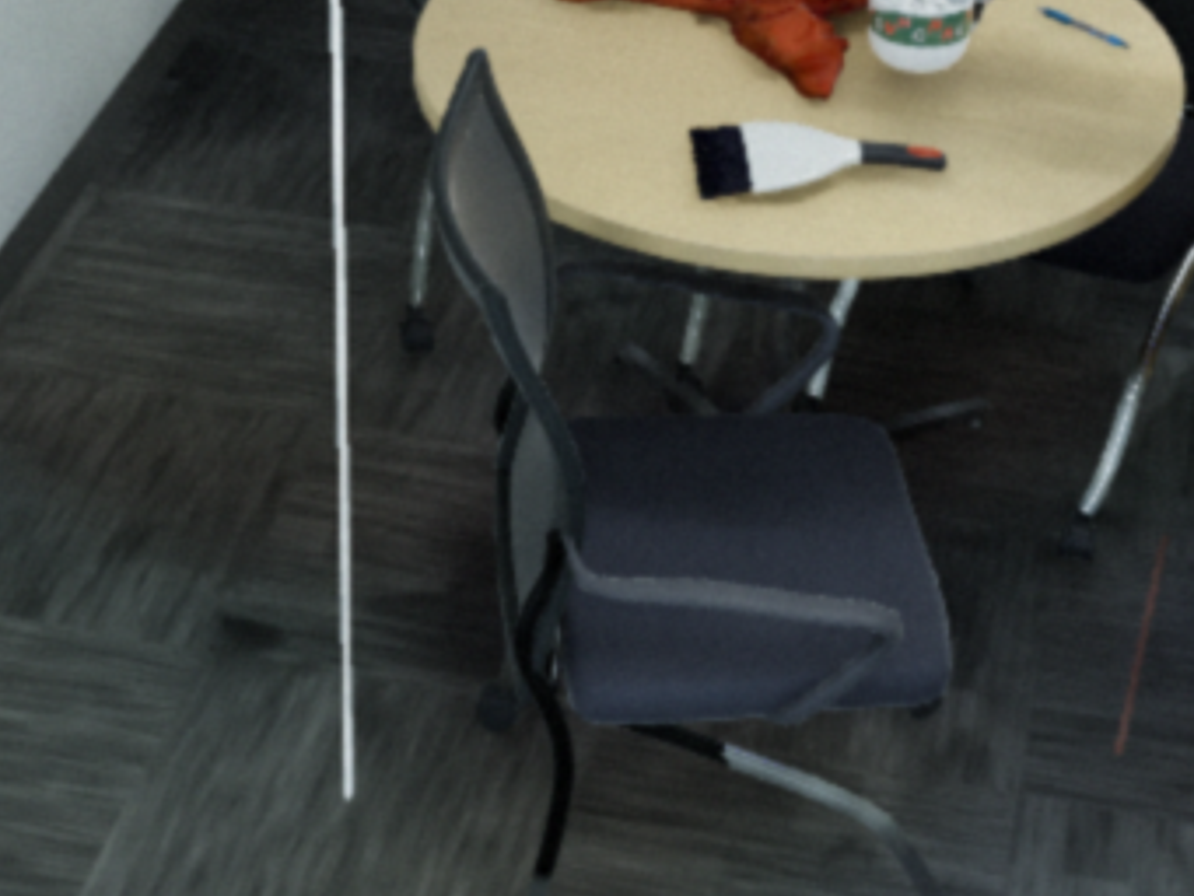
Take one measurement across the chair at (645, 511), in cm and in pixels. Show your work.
Actual size: about 45.8 cm
Endpoints: (494, 523), (906, 491)
Apparent size = sqrt((906 - 494)^2 + (523 - 491)^2) = 413 px
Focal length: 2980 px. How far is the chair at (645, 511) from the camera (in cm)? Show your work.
Depth = focal length * actual size / apparent size = 2980 * 45.8 / 413 = 330.5 cm
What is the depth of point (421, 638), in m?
3.695
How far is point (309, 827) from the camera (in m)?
3.408
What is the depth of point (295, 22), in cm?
502.0
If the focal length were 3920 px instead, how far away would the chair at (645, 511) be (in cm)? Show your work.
Depth = focal length * actual size / apparent size = 3920 * 45.8 / 413 = 434.7 cm
